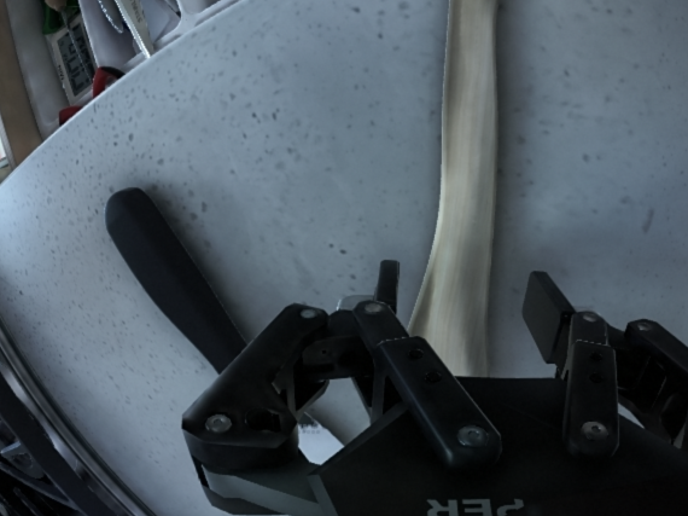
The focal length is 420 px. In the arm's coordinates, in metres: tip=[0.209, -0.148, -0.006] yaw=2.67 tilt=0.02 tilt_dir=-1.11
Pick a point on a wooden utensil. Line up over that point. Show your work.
Wooden utensil: at (458, 273)
Going straight down, the gripper lands at: (459, 274)
Offset right in the picture ≈ 0.000 m
Offset up in the picture ≈ 0.001 m
Picture right, in the arm's axes = (cos(yaw), sin(yaw)) = (cos(2.67), sin(2.67)) = (-0.891, 0.454)
Picture up, in the arm's axes = (-sin(yaw), cos(yaw)) = (-0.454, -0.891)
Move = offset right * picture right + offset up * picture up = 0.000 * (-0.891, 0.454) + 0.001 * (-0.454, -0.891) = (0.000, -0.001) m
Goal = tip + move = (0.209, -0.148) + (0.000, -0.001) = (0.209, -0.149) m
Distance to move = sqrt(0.000^2 + (-0.001)^2) = 0.001 m
Already lined up (within 0.02 m)? 0.001 < 0.02, so yes
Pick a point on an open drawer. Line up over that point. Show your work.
Open drawer: at (5, 88)
Going straight down, the gripper lands at: (459, 274)
Offset right in the picture ≈ -0.388 m
Offset up in the picture ≈ 0.084 m
Picture right, in the arm's axes = (cos(yaw), sin(yaw)) = (cos(2.67), sin(2.67)) = (-0.891, 0.454)
Picture up, in the arm's axes = (-sin(yaw), cos(yaw)) = (-0.454, -0.891)
Move = offset right * picture right + offset up * picture up = -0.388 * (-0.891, 0.454) + 0.084 * (-0.454, -0.891) = (0.308, -0.251) m
Goal = tip + move = (0.209, -0.148) + (0.308, -0.251) = (0.517, -0.399) m
Distance to move = sqrt(0.308^2 + (-0.251)^2) = 0.397 m
Already lined up (within 0.02 m)? 0.397 >= 0.02, so no
